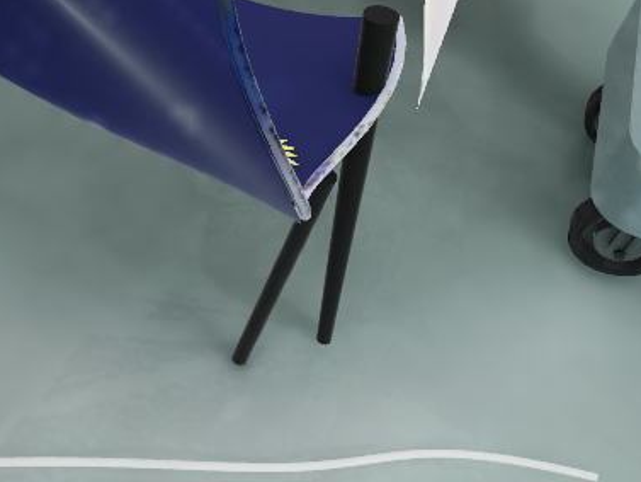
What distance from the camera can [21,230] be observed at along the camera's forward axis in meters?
1.428

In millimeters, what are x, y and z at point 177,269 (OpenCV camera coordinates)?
(-230, 47, 1437)

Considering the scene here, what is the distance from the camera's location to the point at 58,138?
1548 mm

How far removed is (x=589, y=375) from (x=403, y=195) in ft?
1.472

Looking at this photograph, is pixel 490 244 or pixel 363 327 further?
pixel 490 244

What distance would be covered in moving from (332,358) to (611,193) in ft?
1.642

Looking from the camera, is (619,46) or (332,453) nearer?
(332,453)

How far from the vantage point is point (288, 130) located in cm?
102.9

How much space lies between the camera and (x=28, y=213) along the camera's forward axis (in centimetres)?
144.9

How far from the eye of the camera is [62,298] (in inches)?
53.99

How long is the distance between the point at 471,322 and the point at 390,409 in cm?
22.3

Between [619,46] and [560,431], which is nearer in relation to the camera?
[560,431]

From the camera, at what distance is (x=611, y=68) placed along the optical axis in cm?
154.4

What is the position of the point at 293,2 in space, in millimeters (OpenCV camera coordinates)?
(-57, -504, 1866)

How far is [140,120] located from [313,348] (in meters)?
0.606

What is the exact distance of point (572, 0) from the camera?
80.45 inches

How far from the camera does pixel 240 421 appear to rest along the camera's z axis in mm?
1307
